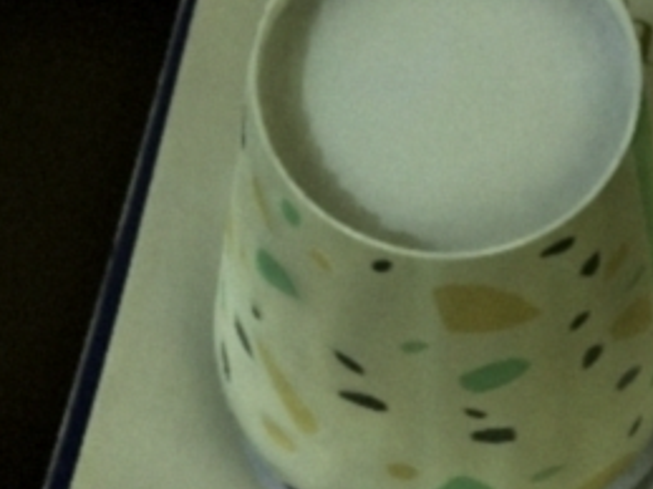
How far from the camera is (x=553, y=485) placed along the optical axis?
69.6 centimetres

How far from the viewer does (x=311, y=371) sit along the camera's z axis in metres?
0.67

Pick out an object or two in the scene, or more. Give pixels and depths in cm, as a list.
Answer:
- patterned cup (533, 306): 63.3 cm

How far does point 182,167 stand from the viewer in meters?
0.73

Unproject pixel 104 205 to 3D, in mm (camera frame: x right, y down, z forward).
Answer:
(-43, -8, 794)

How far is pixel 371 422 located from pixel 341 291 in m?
0.04

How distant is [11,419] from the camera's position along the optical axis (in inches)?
30.72

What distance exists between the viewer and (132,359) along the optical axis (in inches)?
28.29

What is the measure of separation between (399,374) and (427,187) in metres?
0.04

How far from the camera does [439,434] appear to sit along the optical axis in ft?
2.19

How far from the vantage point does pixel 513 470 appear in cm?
68.4

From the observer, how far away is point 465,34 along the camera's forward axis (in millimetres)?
636

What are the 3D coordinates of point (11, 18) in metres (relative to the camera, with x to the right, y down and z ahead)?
(-0.062, -0.044, 0.807)

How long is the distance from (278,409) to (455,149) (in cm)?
7.7
